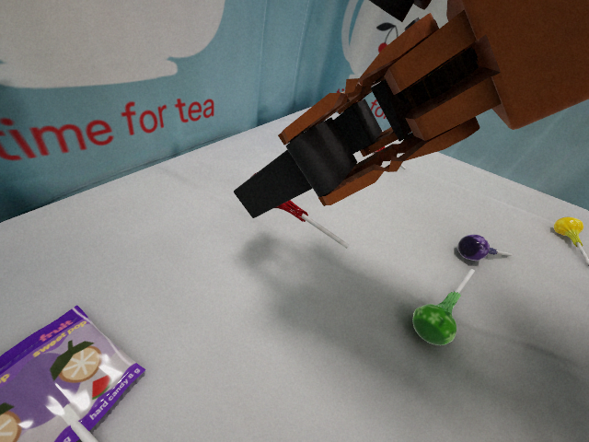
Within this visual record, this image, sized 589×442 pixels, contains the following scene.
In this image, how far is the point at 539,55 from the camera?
4.6cm

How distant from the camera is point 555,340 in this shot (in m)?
0.189

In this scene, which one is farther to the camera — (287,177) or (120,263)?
(120,263)

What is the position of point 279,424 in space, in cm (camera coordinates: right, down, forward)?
(-0.8, 10.3, 11.7)

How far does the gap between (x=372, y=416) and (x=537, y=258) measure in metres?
0.286

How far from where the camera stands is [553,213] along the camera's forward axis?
0.370m

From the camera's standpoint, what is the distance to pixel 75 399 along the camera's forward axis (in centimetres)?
10.5

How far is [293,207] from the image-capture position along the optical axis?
0.152 m

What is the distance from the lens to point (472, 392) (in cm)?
14.6

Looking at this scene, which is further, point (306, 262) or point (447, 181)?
point (447, 181)

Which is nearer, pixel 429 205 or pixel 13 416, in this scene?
pixel 13 416

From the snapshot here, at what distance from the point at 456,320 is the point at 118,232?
0.908ft

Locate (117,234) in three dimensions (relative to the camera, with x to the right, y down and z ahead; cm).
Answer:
(-13.8, 1.0, 17.9)

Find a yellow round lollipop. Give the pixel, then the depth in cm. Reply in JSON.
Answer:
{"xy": [569, 227], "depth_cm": 30.7}

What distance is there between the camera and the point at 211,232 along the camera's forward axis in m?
0.199

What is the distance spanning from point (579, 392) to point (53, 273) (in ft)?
1.194

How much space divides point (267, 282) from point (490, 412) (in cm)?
16.0

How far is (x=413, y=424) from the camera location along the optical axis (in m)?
0.128

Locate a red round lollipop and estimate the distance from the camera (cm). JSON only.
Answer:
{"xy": [294, 208], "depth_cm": 15.2}

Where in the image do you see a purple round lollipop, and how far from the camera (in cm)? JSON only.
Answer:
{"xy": [476, 247], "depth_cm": 22.5}

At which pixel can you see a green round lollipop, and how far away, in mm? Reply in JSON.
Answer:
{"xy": [431, 328], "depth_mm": 151}
